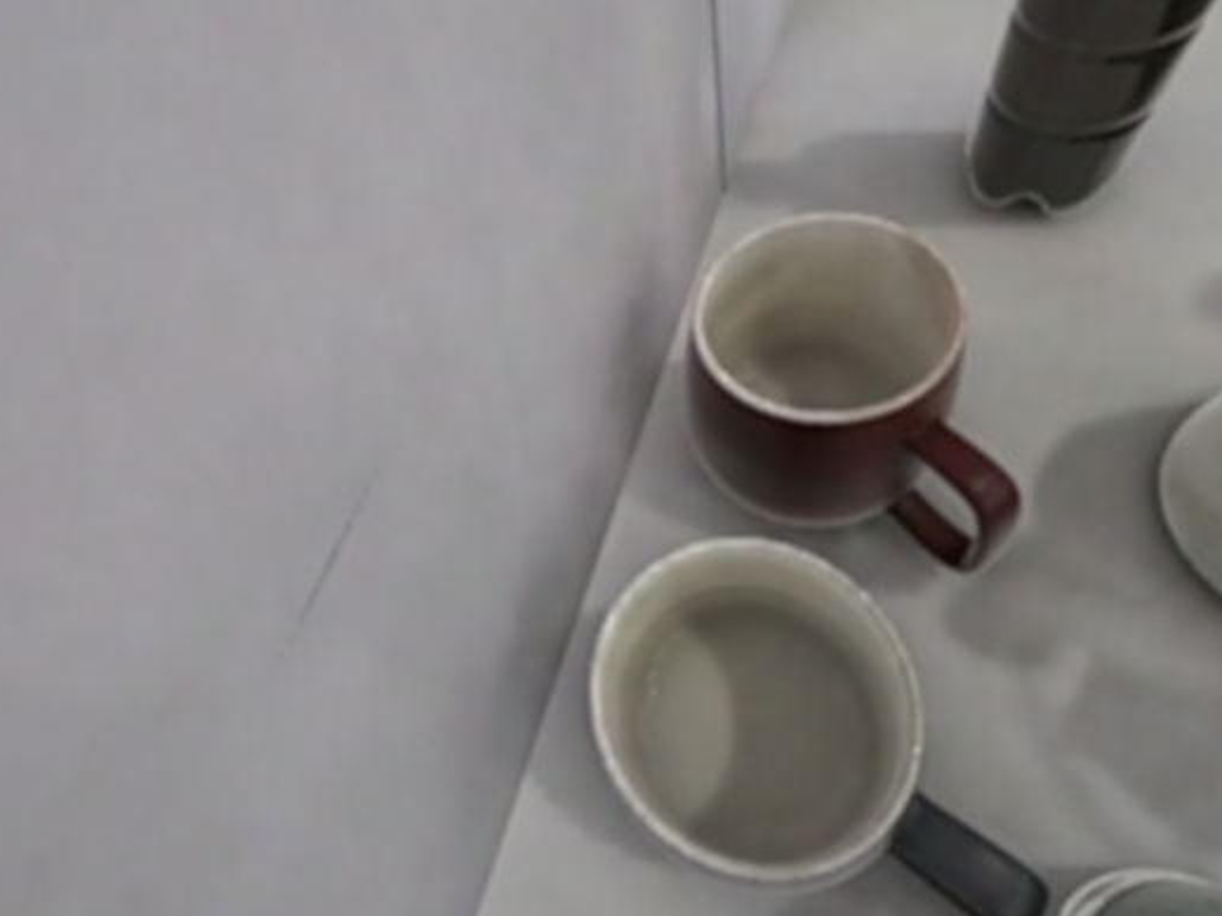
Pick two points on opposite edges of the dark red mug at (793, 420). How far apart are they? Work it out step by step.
Real size: about 8.8 cm
Edges: (695, 449), (962, 372)
Apparent size = sqrt((962 - 695)^2 + (449 - 372)^2) = 278 px
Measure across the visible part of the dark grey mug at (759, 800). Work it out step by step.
Real size: about 6.8 cm
Edges: (668, 855), (922, 703)
Apparent size = sqrt((922 - 668)^2 + (855 - 703)^2) = 296 px
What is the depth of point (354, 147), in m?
0.113
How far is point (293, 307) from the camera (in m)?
0.108
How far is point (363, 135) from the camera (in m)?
0.115
